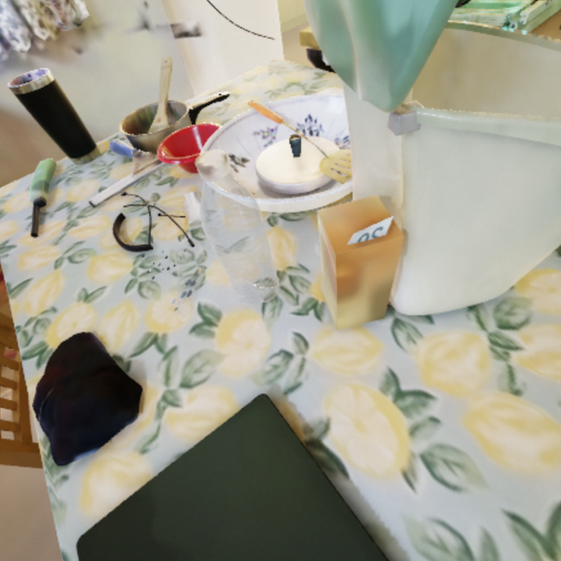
<question>Looking at the black tumbler @ x=50, y=102, how wide is it?
a. 0.13 m
b. 0.21 m
c. 0.08 m</question>
<answer>c. 0.08 m</answer>
<question>Could a parallel gripper set to 0.1 m close around the clear plastic bottle @ x=225, y=212?
a. Yes
b. No</question>
<answer>a. Yes</answer>
